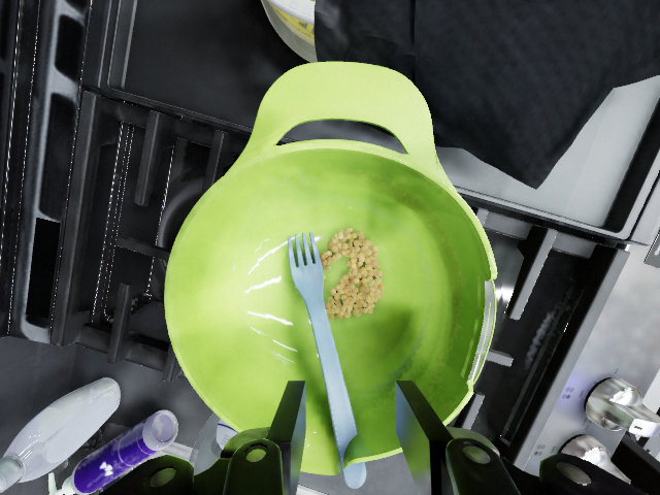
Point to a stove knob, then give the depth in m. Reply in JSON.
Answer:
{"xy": [607, 409], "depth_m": 0.241}

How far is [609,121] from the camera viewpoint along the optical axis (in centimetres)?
20.0

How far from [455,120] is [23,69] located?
350 millimetres

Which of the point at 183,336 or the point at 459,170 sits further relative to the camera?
the point at 459,170

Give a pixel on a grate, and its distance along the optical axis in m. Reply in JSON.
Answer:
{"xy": [102, 119], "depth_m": 0.227}

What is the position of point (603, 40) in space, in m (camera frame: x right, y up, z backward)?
(0.140, 0.106, -0.130)

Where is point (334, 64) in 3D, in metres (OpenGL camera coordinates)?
(0.002, 0.092, -0.128)

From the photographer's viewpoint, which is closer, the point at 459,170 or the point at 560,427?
the point at 459,170

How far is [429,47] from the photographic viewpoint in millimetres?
132

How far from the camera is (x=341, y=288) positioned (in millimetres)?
218

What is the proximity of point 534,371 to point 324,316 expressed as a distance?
0.765ft

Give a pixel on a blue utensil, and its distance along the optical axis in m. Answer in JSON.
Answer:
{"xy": [340, 416], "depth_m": 0.171}

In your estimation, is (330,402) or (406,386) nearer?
(406,386)

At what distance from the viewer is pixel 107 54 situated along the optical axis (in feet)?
0.685

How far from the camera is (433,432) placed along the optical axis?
0.233ft

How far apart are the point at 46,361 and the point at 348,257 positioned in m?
0.442

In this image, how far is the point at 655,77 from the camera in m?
0.196

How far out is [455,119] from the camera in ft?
0.508

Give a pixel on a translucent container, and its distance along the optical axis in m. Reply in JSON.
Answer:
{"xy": [73, 430], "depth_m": 0.319}

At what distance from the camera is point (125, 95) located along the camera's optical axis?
212 mm

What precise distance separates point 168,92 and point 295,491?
28.3 cm

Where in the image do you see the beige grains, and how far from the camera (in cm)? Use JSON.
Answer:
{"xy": [340, 248], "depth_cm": 21.2}

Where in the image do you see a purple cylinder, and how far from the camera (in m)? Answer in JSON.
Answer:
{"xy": [123, 460], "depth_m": 0.339}
